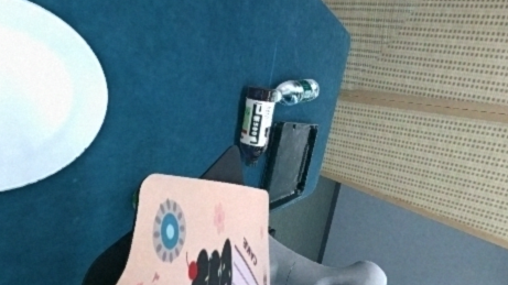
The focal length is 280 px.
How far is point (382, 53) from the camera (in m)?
1.26
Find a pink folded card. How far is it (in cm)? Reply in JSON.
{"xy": [225, 277], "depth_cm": 23.5}
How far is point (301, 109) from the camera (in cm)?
93.4
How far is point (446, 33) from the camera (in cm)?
113.4
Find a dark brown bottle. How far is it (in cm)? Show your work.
Pixel: (256, 117)
Opposite edges: (251, 160), (262, 88)
Size in the image = √((262 − 251)² + (160 − 88)²) = 73 px
Real size ≈ 17.5 cm
Depth = focal length × real size / size in the image = 280 × 17.5 / 73 = 67.1 cm
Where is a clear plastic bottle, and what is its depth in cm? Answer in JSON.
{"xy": [307, 94], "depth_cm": 79.4}
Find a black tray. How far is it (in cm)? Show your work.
Pixel: (284, 171)
Opposite edges: (278, 207), (296, 122)
Size in the image = √((296 − 278)² + (207 − 122)²) = 87 px
Real size ≈ 28.4 cm
Depth = focal length × real size / size in the image = 280 × 28.4 / 87 = 91.4 cm
